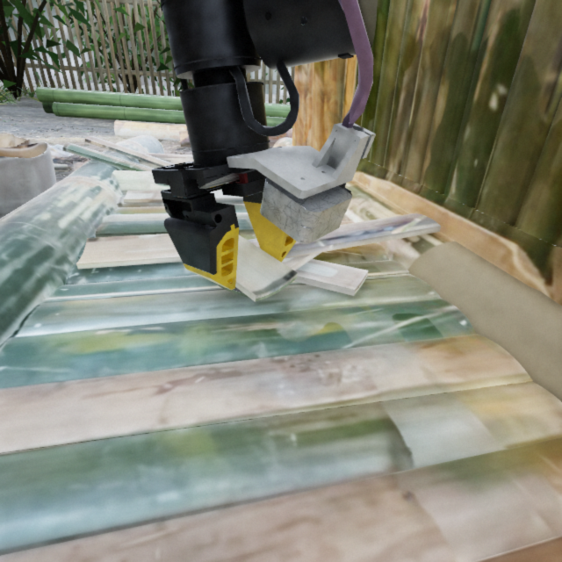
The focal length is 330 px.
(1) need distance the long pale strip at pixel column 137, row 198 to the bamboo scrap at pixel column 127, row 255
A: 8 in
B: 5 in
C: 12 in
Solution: A
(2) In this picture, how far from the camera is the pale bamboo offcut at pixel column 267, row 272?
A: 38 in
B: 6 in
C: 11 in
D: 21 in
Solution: C
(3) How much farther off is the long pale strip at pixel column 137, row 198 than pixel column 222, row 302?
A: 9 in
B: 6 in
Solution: A
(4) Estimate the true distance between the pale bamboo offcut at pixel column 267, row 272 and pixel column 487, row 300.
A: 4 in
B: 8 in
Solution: B
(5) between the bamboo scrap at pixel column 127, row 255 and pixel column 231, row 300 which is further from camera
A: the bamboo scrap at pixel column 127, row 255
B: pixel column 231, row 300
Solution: A
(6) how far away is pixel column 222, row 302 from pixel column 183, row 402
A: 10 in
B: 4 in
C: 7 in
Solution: B
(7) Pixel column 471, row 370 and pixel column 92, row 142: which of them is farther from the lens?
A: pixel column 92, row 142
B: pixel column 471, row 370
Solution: A
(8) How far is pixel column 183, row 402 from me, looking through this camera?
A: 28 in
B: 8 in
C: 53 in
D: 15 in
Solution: B
